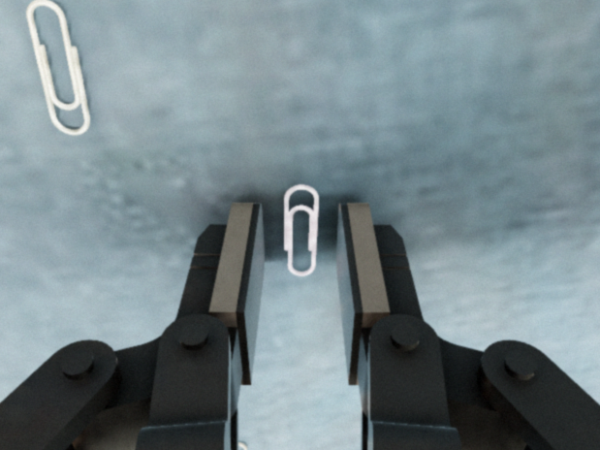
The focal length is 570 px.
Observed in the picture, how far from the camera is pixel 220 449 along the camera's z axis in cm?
7.7

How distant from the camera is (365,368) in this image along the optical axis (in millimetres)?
102

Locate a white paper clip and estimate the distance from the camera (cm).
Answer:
(314, 218), 13.7 cm

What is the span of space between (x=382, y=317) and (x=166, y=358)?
0.130 ft

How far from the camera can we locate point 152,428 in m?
0.081

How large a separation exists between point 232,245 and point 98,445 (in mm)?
45

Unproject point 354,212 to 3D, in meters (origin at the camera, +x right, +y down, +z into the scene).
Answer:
(0.012, -0.003, 0.129)

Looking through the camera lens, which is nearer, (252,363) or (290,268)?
(252,363)

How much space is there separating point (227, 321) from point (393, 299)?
3.3 centimetres

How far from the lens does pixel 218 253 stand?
12.4 centimetres

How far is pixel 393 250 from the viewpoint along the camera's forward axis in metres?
0.124

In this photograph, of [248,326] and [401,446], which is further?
[248,326]

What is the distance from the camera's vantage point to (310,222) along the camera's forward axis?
0.453 ft

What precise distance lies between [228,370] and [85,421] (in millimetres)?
23

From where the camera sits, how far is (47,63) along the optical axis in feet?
0.372

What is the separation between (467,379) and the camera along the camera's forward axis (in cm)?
9.8

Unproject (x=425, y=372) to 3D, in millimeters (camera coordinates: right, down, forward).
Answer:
(20, 24, 93)

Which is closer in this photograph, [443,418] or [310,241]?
[443,418]
